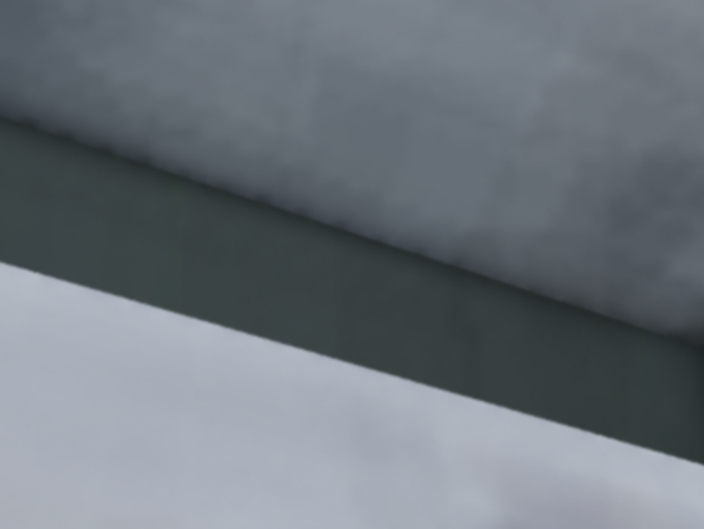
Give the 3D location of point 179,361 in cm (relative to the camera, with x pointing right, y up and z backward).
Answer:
(-3.5, -2.0, -28.8)

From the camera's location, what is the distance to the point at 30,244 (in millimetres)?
543

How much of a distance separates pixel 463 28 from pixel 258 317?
144 mm

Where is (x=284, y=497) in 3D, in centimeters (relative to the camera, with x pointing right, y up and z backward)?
(-1.4, -4.7, -28.4)

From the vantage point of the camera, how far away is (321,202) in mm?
614

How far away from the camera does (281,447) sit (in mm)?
290

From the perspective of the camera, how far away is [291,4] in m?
0.518

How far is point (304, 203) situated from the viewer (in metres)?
0.615

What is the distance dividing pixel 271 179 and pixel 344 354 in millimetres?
81

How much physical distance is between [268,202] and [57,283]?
0.333 meters

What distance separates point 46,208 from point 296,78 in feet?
0.363

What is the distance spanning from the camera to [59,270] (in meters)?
0.543

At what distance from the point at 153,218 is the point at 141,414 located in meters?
0.309

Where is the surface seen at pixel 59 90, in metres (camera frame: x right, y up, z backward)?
(-0.115, 0.068, -0.555)

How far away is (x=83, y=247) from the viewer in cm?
55.5

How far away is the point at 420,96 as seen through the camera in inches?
22.01

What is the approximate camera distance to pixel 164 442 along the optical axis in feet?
0.907
